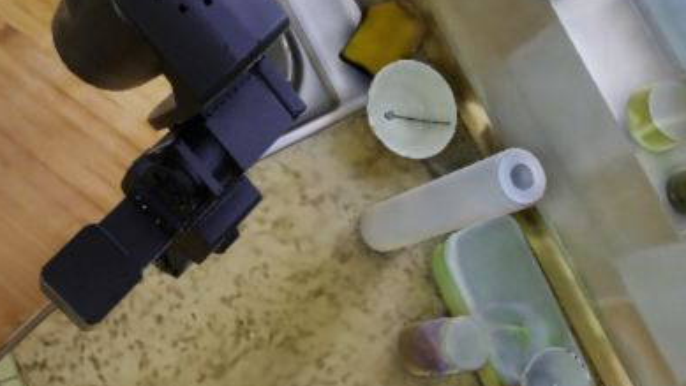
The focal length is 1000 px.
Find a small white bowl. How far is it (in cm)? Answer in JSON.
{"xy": [408, 99], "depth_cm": 120.0}
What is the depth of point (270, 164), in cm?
113.0
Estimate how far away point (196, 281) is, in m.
1.059
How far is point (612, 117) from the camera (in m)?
1.035
